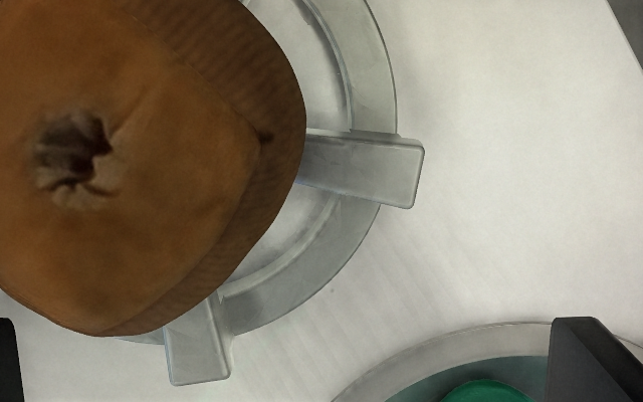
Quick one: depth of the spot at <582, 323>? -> roughly 3.9 inches
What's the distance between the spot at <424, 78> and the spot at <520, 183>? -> roughly 1.7 inches
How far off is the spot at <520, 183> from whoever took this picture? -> roughly 7.8 inches
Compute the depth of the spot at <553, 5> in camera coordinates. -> roughly 7.3 inches
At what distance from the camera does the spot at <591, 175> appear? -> roughly 7.8 inches
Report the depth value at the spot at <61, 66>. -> roughly 4.4 inches
